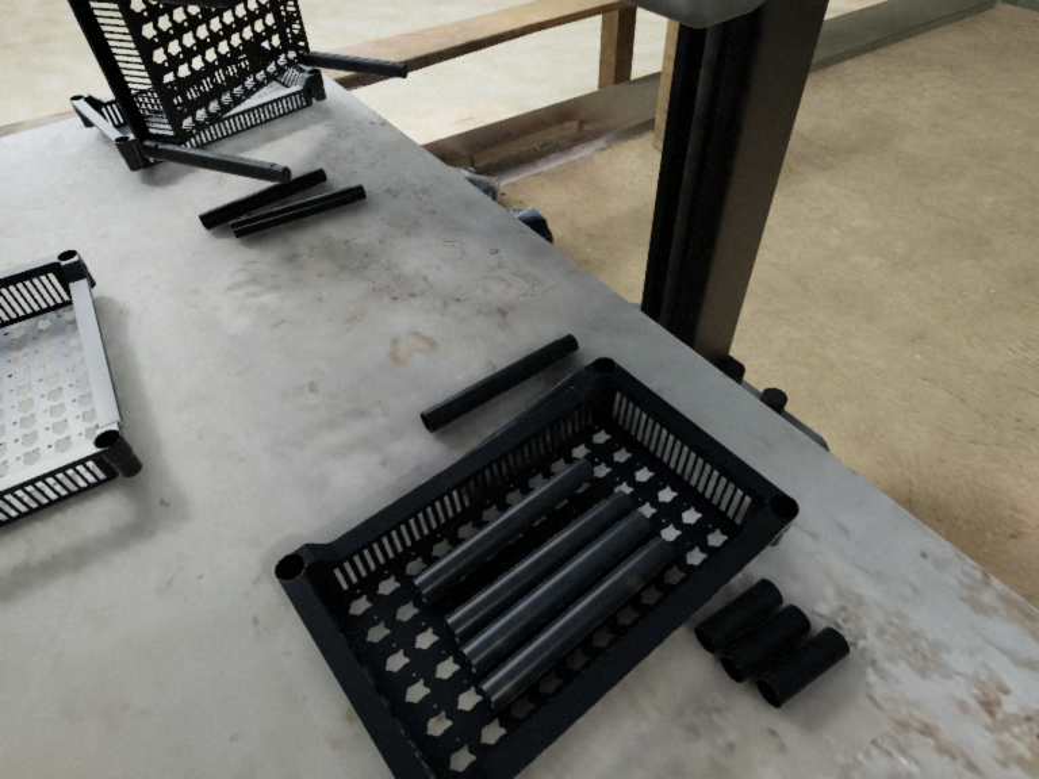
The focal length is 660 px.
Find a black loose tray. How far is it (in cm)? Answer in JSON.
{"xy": [383, 707], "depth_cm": 31.3}
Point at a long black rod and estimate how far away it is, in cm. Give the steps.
Pixel: (267, 199)
Endpoints: (201, 223), (325, 173)
Span in the image = sqrt((325 - 201)^2 + (223 - 173)^2) = 134 px
Actual span ≈ 13.9 cm
Distance = focal length * actual span / span in the image = 660 * 13.9 / 134 = 68.5 cm
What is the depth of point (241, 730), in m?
0.350
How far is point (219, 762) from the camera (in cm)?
34.0
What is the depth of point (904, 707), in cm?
34.6
